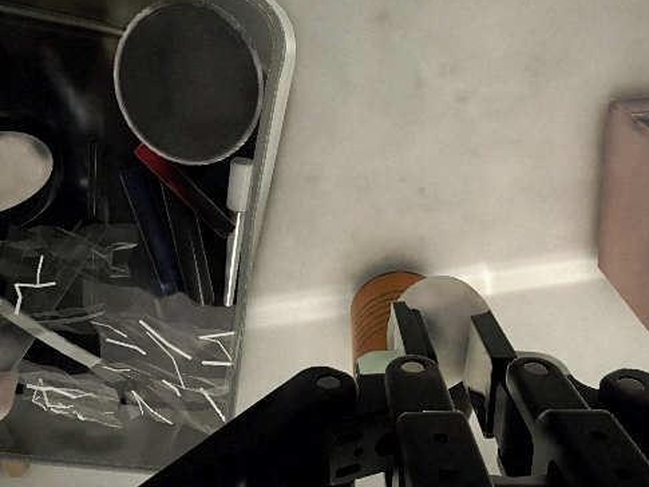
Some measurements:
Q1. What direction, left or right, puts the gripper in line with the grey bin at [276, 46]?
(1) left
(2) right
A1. (1) left

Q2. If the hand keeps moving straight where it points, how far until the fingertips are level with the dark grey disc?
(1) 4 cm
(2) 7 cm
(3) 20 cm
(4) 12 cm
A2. (2) 7 cm

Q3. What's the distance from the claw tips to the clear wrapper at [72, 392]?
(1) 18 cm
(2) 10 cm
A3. (1) 18 cm

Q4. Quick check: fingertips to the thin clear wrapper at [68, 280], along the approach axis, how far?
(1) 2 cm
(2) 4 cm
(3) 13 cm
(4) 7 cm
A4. (4) 7 cm

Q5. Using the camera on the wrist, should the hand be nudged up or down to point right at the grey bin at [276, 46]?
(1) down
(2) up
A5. (2) up

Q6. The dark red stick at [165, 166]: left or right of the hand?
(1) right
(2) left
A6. (2) left

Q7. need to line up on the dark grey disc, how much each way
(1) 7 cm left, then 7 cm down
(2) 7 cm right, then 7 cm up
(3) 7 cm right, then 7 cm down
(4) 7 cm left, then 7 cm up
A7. (4) 7 cm left, then 7 cm up

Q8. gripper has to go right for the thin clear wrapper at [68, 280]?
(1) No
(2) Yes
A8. (1) No

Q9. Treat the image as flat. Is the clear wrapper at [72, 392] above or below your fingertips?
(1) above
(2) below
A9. (2) below

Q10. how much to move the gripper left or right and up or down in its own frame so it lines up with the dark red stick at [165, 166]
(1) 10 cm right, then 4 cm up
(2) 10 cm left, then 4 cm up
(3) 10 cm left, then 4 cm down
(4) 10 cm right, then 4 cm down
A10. (2) 10 cm left, then 4 cm up

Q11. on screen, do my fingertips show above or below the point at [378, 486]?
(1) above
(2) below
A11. (1) above

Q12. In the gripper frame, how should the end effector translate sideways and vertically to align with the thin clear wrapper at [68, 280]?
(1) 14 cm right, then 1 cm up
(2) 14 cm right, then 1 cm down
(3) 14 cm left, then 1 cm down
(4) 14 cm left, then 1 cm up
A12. (3) 14 cm left, then 1 cm down

